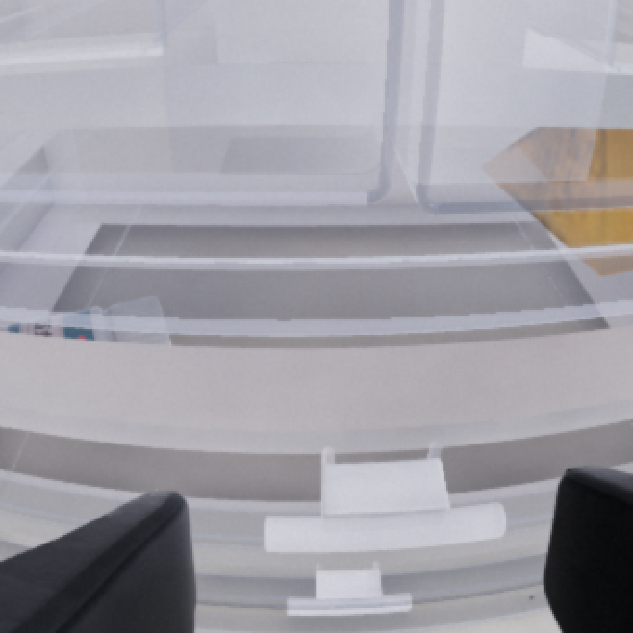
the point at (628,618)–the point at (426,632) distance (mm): 115
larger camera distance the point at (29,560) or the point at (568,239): point at (568,239)
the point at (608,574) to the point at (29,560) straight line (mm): 62
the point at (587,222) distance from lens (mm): 135
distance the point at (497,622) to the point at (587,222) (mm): 124
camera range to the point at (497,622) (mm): 148
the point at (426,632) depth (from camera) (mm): 148
